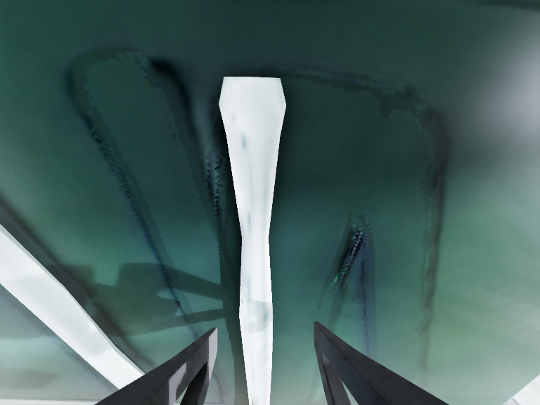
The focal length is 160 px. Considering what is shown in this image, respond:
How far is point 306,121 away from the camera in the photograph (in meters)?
0.075

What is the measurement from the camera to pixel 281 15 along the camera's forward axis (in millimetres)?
62

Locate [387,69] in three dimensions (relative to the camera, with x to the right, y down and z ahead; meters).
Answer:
(0.051, -0.057, 0.068)

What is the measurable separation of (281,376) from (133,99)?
0.239 meters

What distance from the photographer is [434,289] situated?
0.370ft

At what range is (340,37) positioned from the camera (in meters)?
0.064

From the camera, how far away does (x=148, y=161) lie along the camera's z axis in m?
0.081

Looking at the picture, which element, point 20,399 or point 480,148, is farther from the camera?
point 20,399

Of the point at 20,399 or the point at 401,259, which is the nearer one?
the point at 401,259

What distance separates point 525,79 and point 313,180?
100mm

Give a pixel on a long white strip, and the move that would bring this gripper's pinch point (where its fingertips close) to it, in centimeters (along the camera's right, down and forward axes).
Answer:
(255, 173), offset (-0.4, -9.1, -2.5)

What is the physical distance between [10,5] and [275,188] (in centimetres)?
12.5

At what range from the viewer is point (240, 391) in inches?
6.34

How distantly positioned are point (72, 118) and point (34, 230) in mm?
77

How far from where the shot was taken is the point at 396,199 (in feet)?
0.290

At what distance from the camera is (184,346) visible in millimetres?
134

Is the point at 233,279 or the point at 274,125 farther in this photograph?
the point at 233,279

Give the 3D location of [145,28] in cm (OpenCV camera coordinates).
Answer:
(-4.9, -6.9, 6.3)
